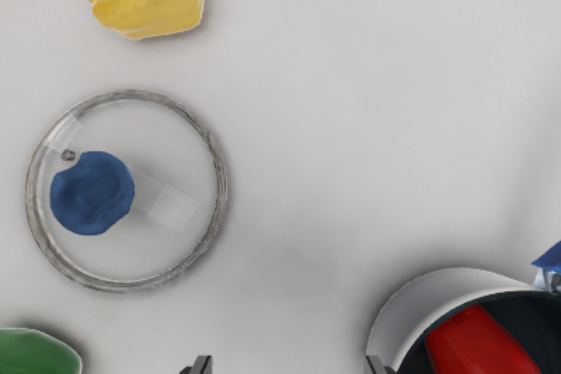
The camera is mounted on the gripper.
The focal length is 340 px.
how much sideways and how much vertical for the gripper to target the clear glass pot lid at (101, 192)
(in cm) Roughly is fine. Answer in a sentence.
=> To face the clear glass pot lid head-on, the hand should translate 14 cm left and 9 cm up.
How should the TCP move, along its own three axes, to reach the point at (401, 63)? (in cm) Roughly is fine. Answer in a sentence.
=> Measured from the fingertips in the gripper's own frame, the point at (401, 63) lies 10 cm right, 20 cm up and 10 cm forward.
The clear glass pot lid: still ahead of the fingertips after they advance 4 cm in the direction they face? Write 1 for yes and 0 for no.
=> 1
